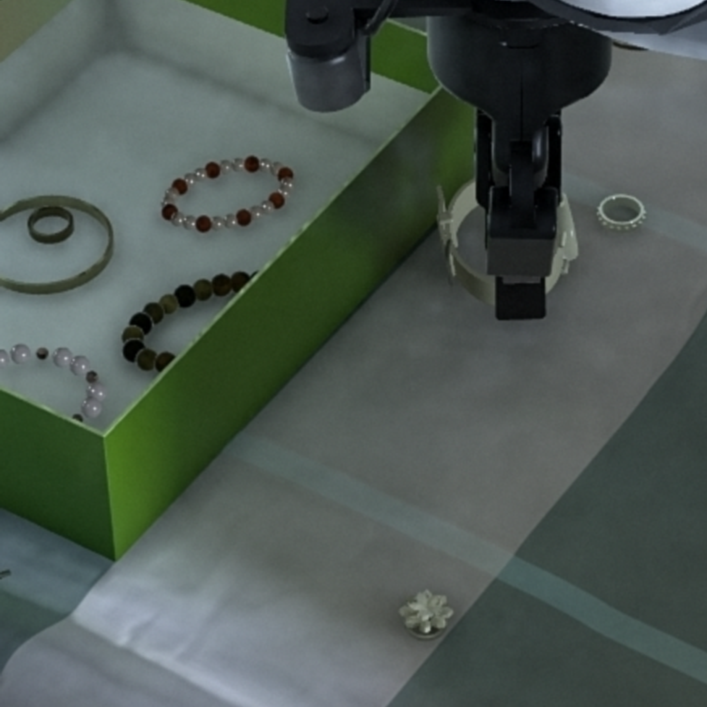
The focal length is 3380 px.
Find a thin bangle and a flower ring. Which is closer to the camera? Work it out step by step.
Thin bangle: pixel (36, 287), depth ≈ 146.5 cm
Flower ring: pixel (431, 607), depth ≈ 132.6 cm
Depths: 132.6 < 146.5
Closer: flower ring
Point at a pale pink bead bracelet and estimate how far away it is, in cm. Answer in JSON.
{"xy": [99, 392], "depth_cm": 141.5}
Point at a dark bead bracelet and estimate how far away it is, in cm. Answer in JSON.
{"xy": [141, 355], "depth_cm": 143.0}
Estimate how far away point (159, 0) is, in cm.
156.9
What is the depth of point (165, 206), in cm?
150.2
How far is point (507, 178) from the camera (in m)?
1.37
